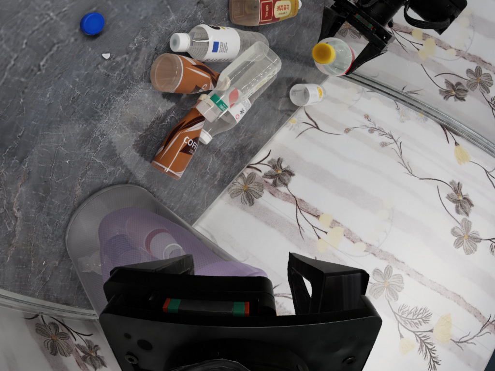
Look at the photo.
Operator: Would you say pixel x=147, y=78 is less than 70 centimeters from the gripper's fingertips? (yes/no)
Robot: yes
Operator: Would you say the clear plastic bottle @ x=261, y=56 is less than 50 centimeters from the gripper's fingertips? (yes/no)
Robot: yes
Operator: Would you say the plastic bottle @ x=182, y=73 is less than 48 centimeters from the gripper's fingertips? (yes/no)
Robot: yes
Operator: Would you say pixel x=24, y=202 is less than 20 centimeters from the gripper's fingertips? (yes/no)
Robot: no
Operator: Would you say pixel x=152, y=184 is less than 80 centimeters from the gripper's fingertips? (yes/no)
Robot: yes
